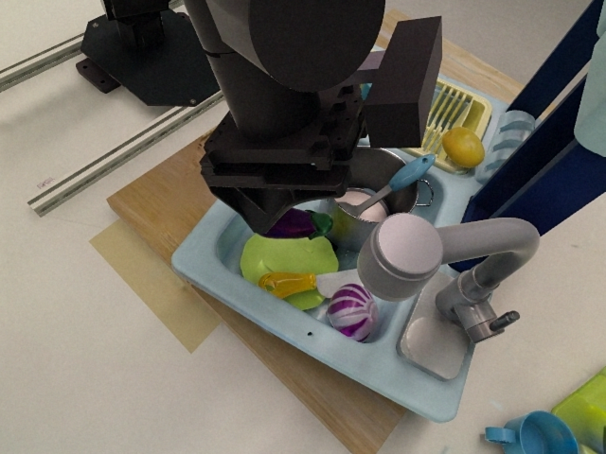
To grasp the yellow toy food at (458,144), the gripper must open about 1.9 inches.
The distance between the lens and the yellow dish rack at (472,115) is 19.9 inches.
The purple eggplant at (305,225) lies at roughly 13.7 inches from the camera.
